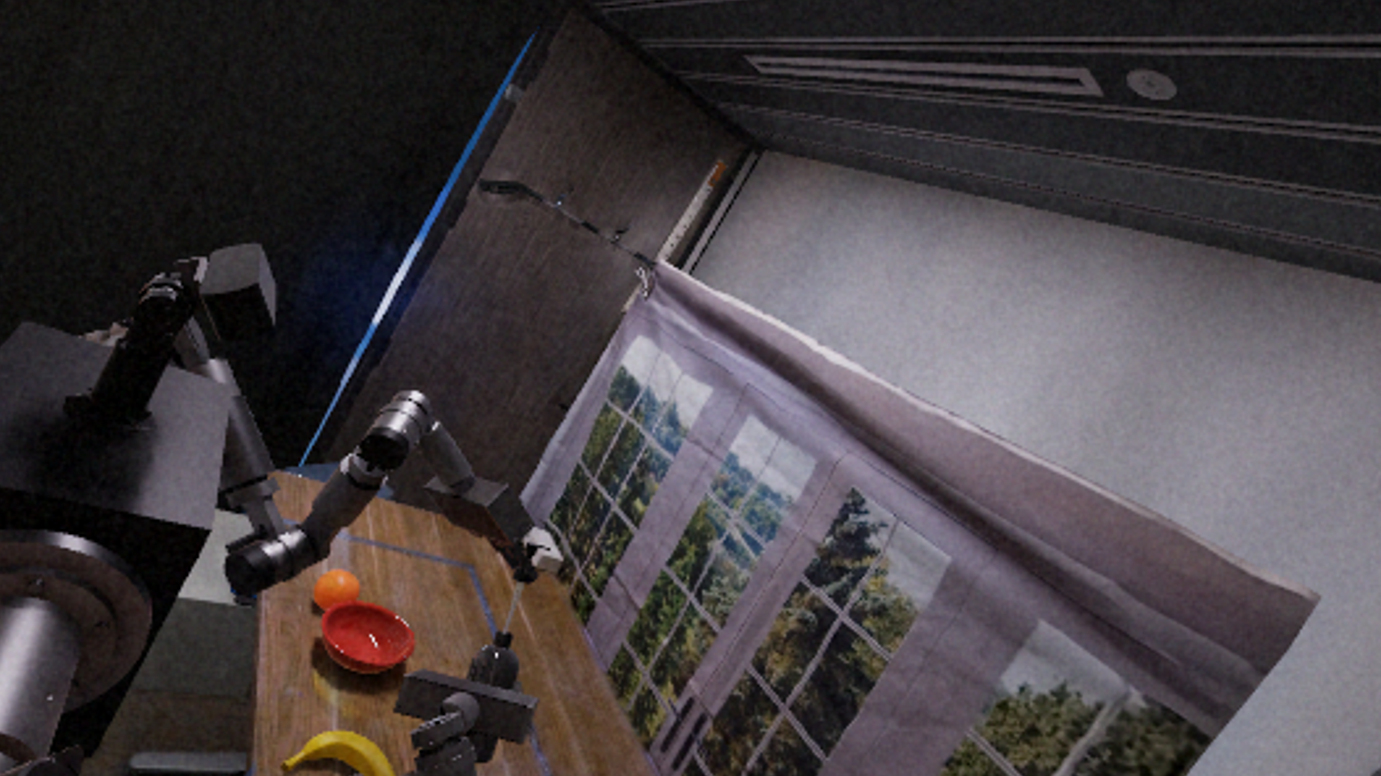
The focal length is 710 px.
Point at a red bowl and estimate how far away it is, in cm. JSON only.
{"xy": [344, 625], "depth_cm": 128.4}
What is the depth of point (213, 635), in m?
2.002
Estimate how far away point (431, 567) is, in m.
1.643
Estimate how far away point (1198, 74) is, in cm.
112.0
